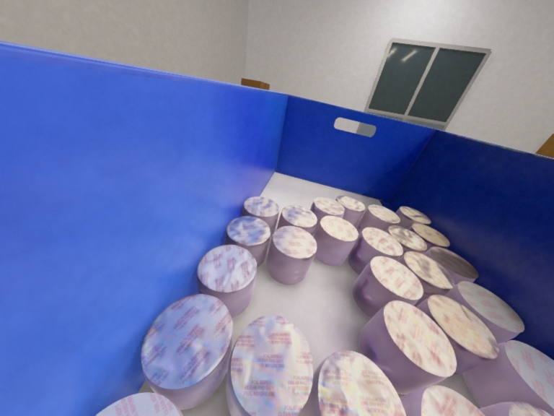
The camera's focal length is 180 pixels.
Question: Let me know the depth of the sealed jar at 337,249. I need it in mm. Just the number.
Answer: 271

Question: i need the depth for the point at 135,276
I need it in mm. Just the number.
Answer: 111

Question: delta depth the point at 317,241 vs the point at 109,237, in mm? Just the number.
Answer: 201

